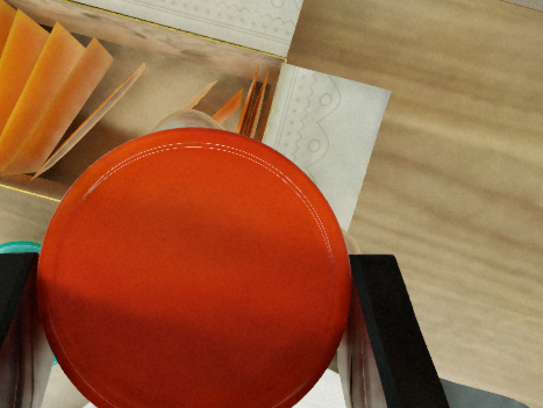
Give the depth of the tea sachet near x=49, y=130 relative to the camera. Measure in m. Answer in a sentence. From where the picture was taken, the tea sachet near x=49, y=130 is about 0.320 m away.
How far apart are the tea sachet near x=49, y=130 and the spot at pixel x=93, y=208 in real space, point to point? Measure in m. Answer in a sentence. Going straight from the tea sachet near x=49, y=130 to the spot at pixel x=93, y=208 covers 0.216 m.
Give me the direct distance from the spot at pixel x=414, y=23 to the spot at pixel x=518, y=173. Measure in m. Answer in a sentence. The vector from the spot at pixel x=414, y=23 to the spot at pixel x=518, y=173 has a length of 0.081 m.
